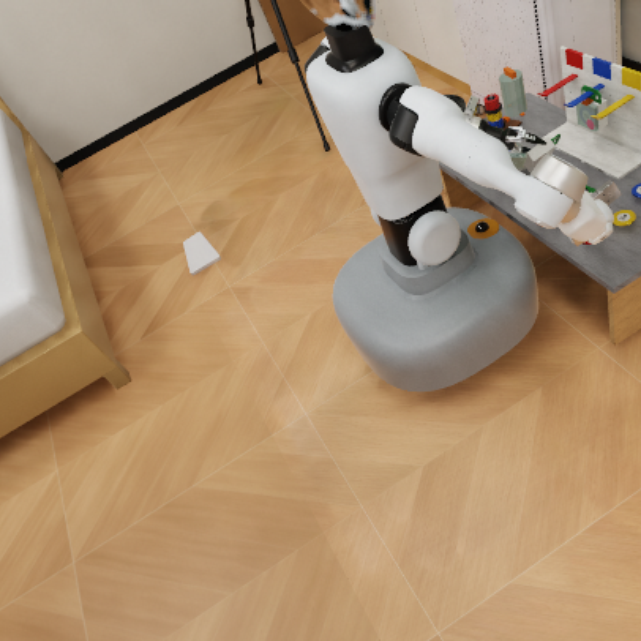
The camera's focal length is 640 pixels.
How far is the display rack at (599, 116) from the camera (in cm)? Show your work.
Physical size ≈ 28.7 cm
Opposite edges: (577, 160), (625, 66)
Size in the image = √((625 − 577)² + (160 − 66)²) = 106 px
Depth = focal length × physical size ÷ size in the image = 640 × 28.7 ÷ 106 = 173.3 cm
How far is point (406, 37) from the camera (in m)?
3.07
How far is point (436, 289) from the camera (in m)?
1.75
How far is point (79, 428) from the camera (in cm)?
223.3
